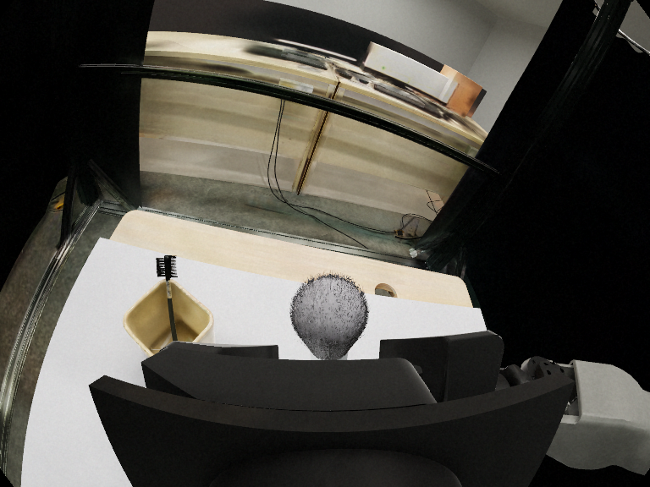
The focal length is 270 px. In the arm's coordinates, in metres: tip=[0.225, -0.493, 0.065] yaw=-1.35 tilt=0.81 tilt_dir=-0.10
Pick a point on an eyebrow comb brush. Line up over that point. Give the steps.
Eyebrow comb brush: at (167, 264)
Where the gripper would land: (319, 363)
Gap right in the image ≈ -0.142 m
Gap up in the image ≈ 0.107 m
Image right, in the arm's axes = (cos(yaw), sin(yaw)) = (cos(-1.35), sin(-1.35)) = (0.219, -0.976)
Image up, in the arm's axes = (-sin(yaw), cos(yaw)) = (0.976, 0.219)
Move = gap right * image right + gap up * image up = -0.142 * (0.219, -0.976) + 0.107 * (0.976, 0.219) = (0.073, 0.162) m
New position = tip + move = (0.225, -0.493) + (0.073, 0.162) = (0.298, -0.331) m
Distance to move = sqrt(0.073^2 + 0.162^2) = 0.178 m
Already lined up (within 0.02 m)? 0.178 >= 0.02, so no
